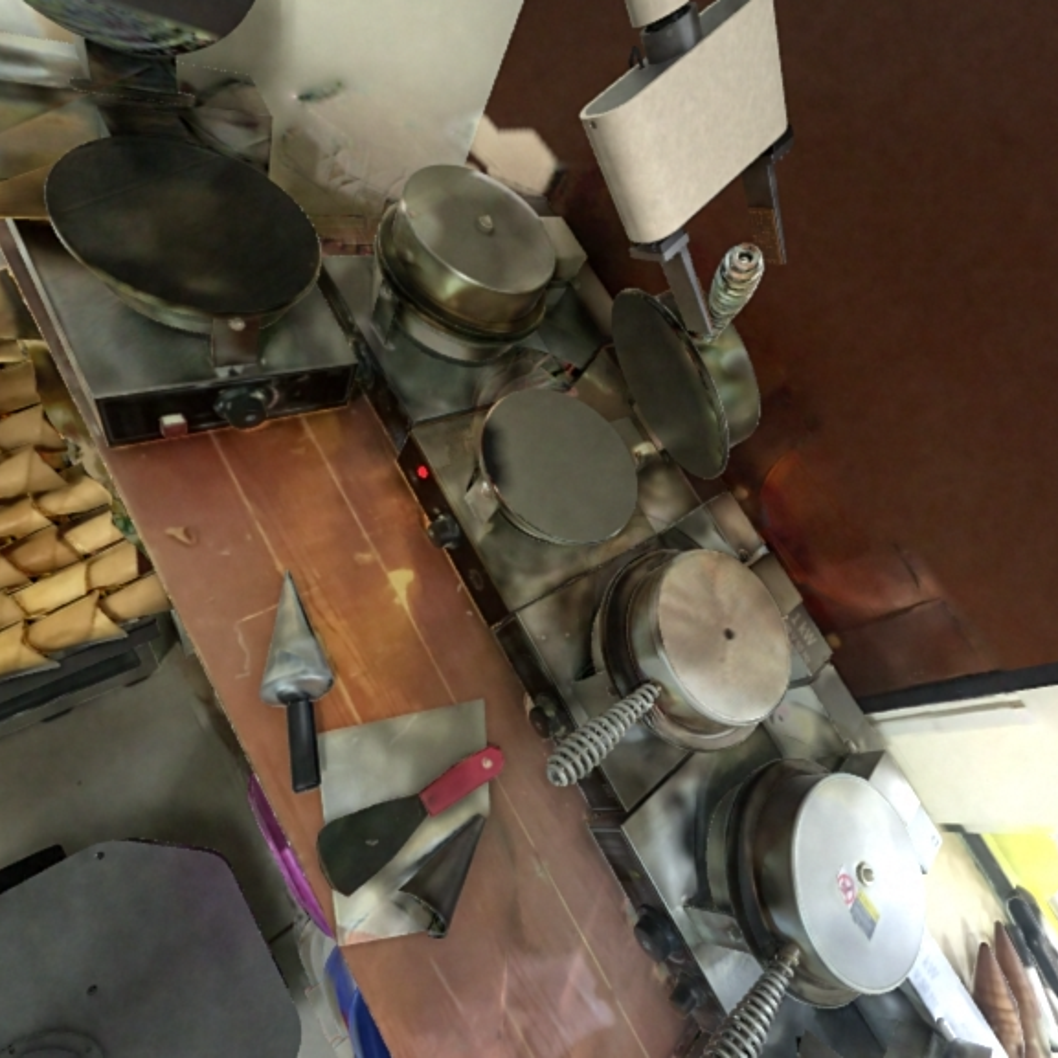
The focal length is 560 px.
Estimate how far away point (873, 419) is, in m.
0.62
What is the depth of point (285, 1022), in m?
0.95
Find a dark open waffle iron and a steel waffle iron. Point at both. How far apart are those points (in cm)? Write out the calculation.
Dark open waffle iron: pixel (144, 195), depth ≈ 51.5 cm
Steel waffle iron: pixel (831, 860), depth ≈ 51.4 cm
Difference across the image ≈ 87.5 cm
Depth difference = 51.5 - 51.4 = 0.1 cm
Straight-line distance = sqrt(difference across the image^2 + depth difference^2) = sqrt(87.5^2 + 0.1^2) = 87.5 cm
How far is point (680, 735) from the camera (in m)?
0.54
